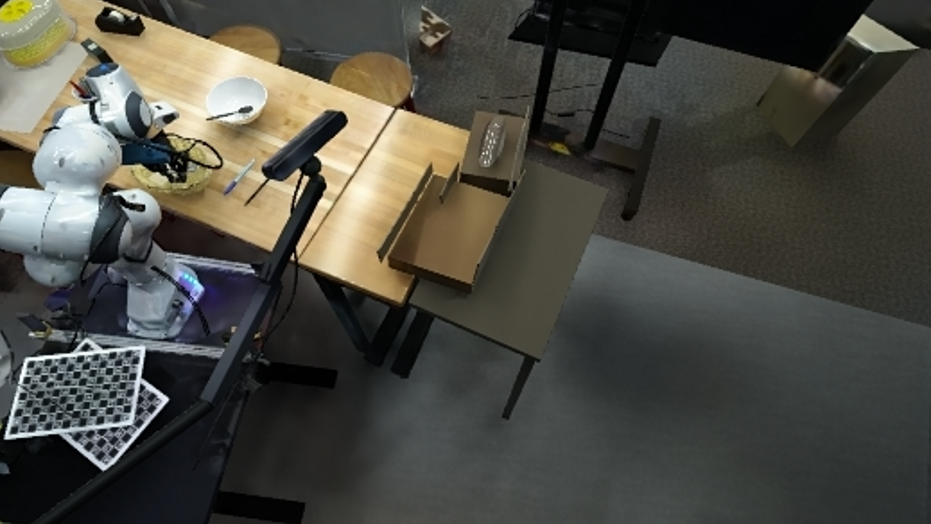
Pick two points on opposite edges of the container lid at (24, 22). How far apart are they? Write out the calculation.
Real size ≈ 15.3 cm
Edge pixels: (7, 1), (37, 39)
Apparent size = √((37 - 7)² + (39 - 1)²) = 48 px
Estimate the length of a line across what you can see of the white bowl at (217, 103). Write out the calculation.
Real size ≈ 14.0 cm
Edge pixels: (236, 77), (236, 123)
Apparent size = 123 - 77 = 46 px
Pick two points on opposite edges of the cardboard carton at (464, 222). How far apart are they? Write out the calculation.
Real size ≈ 24.8 cm
Edge pixels: (410, 197), (496, 237)
Apparent size = √((496 - 410)² + (237 - 197)²) = 95 px
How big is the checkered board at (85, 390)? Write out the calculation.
Real size ≈ 30.1 cm
Edge pixels: (14, 398), (139, 385)
Apparent size = √((139 - 14)² + (398 - 385)²) = 126 px
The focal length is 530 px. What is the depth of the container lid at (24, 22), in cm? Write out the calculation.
Depth = focal length · real size / apparent size = 530 · 15.3 / 48 = 168.9 cm
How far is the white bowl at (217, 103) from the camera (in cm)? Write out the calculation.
Depth = focal length · real size / apparent size = 530 · 14.0 / 46 = 161.3 cm
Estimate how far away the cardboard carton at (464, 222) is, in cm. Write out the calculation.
Depth = focal length · real size / apparent size = 530 · 24.8 / 95 = 138.4 cm
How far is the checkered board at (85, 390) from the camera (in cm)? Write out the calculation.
Depth = focal length · real size / apparent size = 530 · 30.1 / 126 = 126.6 cm
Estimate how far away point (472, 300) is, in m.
1.37
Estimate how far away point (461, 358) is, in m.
2.26
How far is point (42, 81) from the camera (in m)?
1.67
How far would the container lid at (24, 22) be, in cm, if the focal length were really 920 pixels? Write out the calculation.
Depth = focal length · real size / apparent size = 920 · 15.3 / 48 = 293.2 cm
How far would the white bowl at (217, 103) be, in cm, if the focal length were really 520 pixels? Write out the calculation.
Depth = focal length · real size / apparent size = 520 · 14.0 / 46 = 158.3 cm
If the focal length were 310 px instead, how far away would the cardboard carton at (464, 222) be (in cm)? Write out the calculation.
Depth = focal length · real size / apparent size = 310 · 24.8 / 95 = 80.9 cm
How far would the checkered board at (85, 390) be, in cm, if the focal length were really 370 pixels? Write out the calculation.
Depth = focal length · real size / apparent size = 370 · 30.1 / 126 = 88.4 cm
